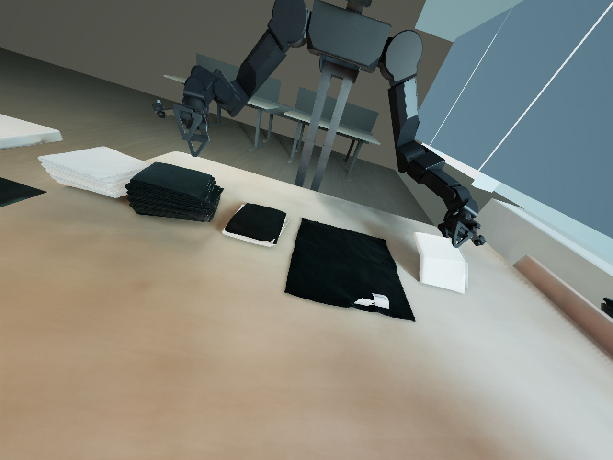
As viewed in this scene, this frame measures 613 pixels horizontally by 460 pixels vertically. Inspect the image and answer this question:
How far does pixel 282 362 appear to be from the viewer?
0.310m

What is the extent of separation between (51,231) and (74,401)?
0.352m

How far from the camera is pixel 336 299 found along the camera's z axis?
1.419 ft

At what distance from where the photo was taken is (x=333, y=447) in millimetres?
249

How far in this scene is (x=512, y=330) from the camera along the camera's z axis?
502 mm

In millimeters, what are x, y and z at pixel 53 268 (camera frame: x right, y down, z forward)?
(-438, 67, 332)

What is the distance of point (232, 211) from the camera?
1.963 ft

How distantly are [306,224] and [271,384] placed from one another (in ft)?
1.414

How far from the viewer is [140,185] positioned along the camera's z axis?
420 millimetres

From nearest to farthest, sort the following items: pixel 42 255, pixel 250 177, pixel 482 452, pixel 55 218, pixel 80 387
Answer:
pixel 80 387
pixel 482 452
pixel 42 255
pixel 55 218
pixel 250 177

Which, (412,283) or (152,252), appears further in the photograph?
(412,283)

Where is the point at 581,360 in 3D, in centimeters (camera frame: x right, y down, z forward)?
(69.1, 32.7, 48.2)

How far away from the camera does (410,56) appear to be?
0.639 metres

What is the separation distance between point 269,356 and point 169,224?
403 millimetres

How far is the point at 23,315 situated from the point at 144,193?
0.262m

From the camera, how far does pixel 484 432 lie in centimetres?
30.4

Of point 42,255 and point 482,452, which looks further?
point 42,255

